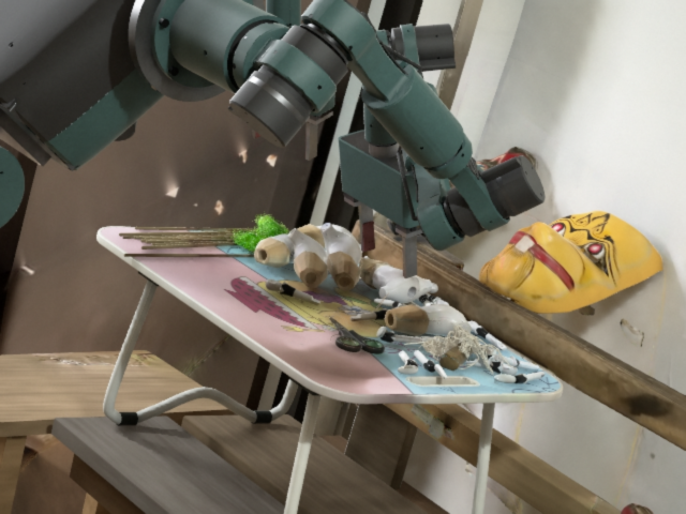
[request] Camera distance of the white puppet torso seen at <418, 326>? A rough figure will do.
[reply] about 2.8 meters
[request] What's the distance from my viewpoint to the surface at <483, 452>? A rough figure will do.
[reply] about 2.9 meters
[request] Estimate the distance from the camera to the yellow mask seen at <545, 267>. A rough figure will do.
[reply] about 3.0 meters
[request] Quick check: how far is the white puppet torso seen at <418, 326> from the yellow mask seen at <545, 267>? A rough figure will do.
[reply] about 0.2 meters
